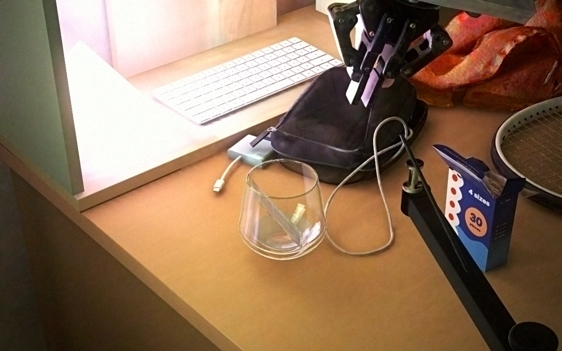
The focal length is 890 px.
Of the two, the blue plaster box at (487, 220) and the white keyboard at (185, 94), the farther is the white keyboard.
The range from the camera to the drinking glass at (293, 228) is 95 cm.
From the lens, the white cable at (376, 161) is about 105 cm away.
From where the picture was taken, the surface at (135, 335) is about 114 cm away.
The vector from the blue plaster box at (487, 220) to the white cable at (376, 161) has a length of 16 cm.
